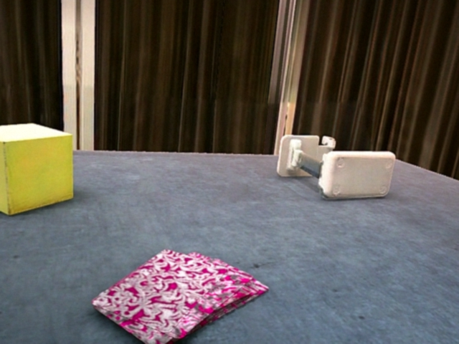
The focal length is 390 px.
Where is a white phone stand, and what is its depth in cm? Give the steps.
Location: (341, 168)
Endpoints: (279, 156), (389, 183)
Size in pixels = √((389 - 279)² + (183 - 156)²) = 113 px
Actual size ≈ 15.8 cm
Depth = focal length · actual size / size in pixels = 390 · 15.8 / 113 = 54.5 cm
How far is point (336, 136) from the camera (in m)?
1.11
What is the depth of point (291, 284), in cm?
29.8
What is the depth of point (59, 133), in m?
0.40
